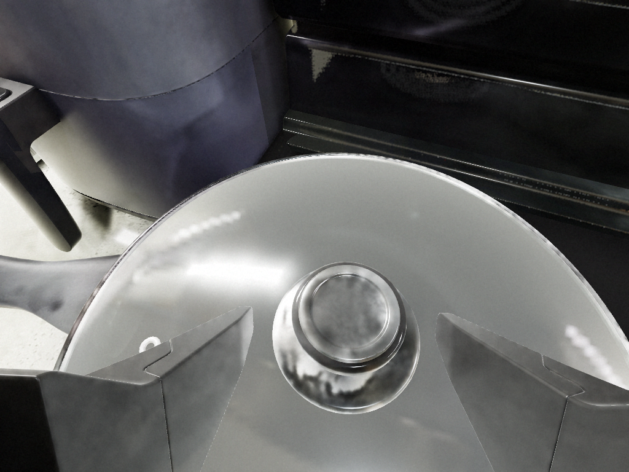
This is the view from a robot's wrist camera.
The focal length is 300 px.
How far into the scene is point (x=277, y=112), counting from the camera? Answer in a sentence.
The scene depth at point (x=277, y=112) is 331 millimeters.

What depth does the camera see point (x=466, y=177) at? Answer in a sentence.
By my estimate, point (x=466, y=177) is 299 millimeters from the camera.

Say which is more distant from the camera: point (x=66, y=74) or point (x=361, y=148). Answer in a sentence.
Between point (x=361, y=148) and point (x=66, y=74), the one that lies farther from the camera is point (x=361, y=148).

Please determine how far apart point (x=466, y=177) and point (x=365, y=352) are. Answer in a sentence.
Going straight from point (x=466, y=177) to point (x=365, y=352) covers 264 millimeters.

